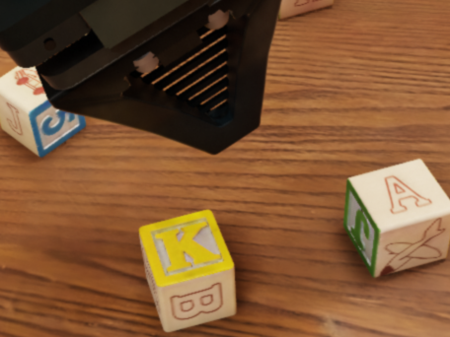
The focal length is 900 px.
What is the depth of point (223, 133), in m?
0.273
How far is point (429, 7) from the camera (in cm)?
46.0
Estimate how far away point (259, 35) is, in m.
0.238
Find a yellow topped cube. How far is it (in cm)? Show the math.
Pixel: (189, 242)
Opposite edges: (176, 217), (203, 323)
Apparent size = sqrt((203 - 176)**2 + (323 - 217)**2) = 109 px
Physical size ~ 4.2 cm
Distance from the camera = focal length * physical size / apparent size = 900 * 4.2 / 109 = 34.7 cm
